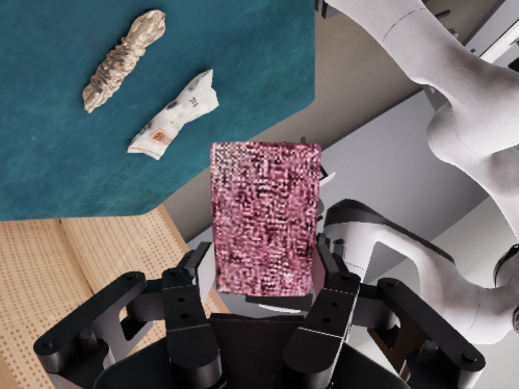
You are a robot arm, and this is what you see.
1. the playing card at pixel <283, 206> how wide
The width of the playing card at pixel <283, 206> is 5.7 centimeters.
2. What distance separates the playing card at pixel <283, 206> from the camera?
Looking through the camera, the playing card at pixel <283, 206> is about 14.4 centimeters away.
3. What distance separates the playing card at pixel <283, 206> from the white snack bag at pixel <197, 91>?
The actual distance between the playing card at pixel <283, 206> and the white snack bag at pixel <197, 91> is close to 39.8 centimeters.
